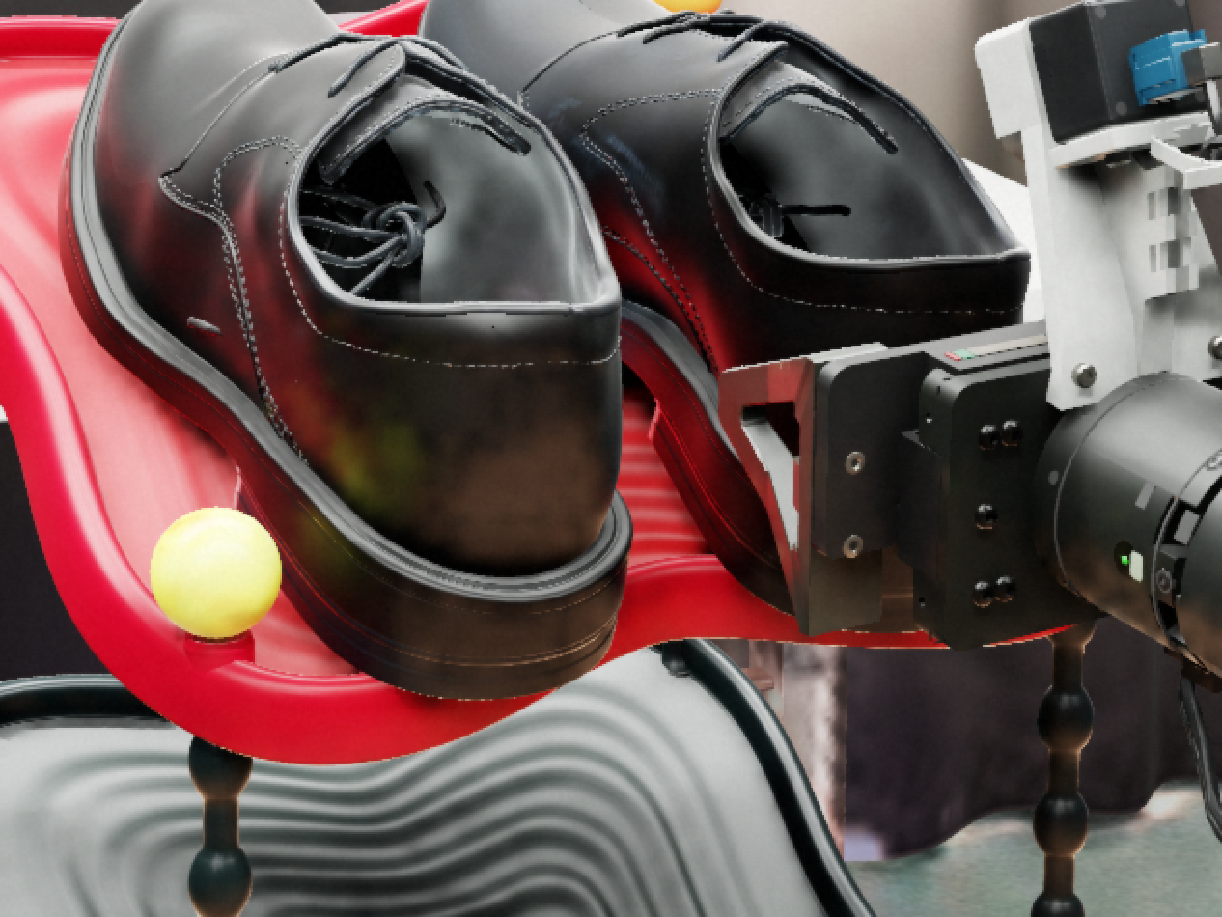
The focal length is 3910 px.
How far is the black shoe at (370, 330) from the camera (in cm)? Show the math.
Physical span ≈ 11.2 cm
Endpoints: (220, 442), (580, 176)
Span in the image = √((580 - 220)² + (442 - 176)²) = 448 px
Depth = focal length × physical span / span in the image = 3910 × 11.2 / 448 = 97.8 cm
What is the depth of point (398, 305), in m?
0.90
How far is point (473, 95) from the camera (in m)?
0.99
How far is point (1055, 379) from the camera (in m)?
0.88
